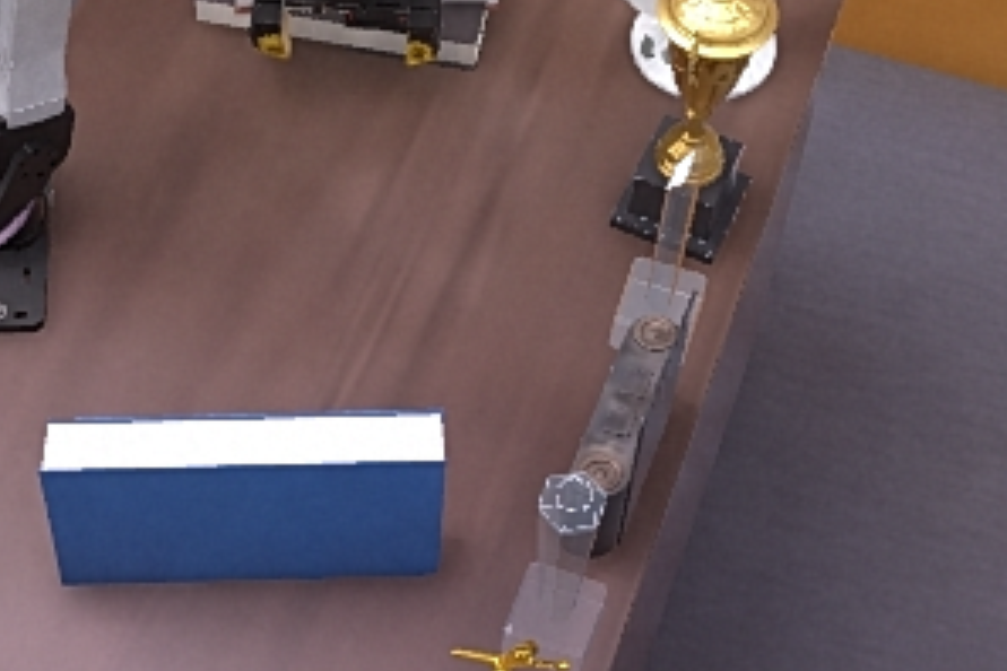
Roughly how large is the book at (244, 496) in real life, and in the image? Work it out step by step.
Real size: about 26.6 cm
Edge pixels: (44, 502), (443, 492)
Apparent size = sqrt((443 - 44)^2 + (502 - 492)^2) = 399 px
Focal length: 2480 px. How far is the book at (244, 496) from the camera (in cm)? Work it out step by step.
Distance from the camera = focal length * real size / apparent size = 2480 * 26.6 / 399 = 165.3 cm
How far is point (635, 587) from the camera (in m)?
1.790
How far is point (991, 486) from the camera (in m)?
2.581
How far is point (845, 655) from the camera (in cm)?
245.5
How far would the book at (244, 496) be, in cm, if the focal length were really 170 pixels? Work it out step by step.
Distance from the camera = focal length * real size / apparent size = 170 * 26.6 / 399 = 11.3 cm
